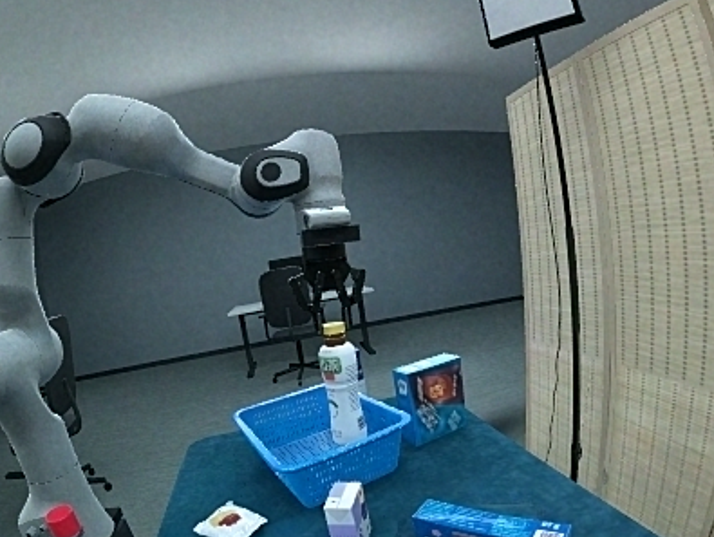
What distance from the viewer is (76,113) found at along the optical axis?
50.2cm

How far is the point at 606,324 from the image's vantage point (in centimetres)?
104.3

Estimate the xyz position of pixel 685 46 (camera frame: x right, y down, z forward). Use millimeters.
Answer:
(716, -558, 609)

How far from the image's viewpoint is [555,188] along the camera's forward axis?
4.010 feet

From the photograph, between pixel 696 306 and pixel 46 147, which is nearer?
pixel 46 147

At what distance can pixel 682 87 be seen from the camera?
0.655 metres

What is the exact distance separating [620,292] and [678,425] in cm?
41.9

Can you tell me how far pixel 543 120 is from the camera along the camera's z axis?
4.048 feet

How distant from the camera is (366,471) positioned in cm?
63.8

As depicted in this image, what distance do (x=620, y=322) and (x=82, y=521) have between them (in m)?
1.374

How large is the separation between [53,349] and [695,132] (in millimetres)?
1365

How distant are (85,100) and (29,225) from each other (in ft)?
0.702

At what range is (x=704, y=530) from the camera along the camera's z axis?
59.1 cm

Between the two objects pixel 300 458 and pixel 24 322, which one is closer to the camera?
pixel 24 322

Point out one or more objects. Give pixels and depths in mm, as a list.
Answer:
- lamp stand [505,11]: 901 mm
- blue basket [385,442]: 651 mm
- long blue box [472,530]: 417 mm
- small box [346,512]: 454 mm

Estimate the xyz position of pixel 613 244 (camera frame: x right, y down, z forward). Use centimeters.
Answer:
(72.9, -9.0, 99.0)

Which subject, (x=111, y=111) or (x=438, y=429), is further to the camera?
(x=438, y=429)

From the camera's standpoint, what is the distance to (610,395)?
1032mm
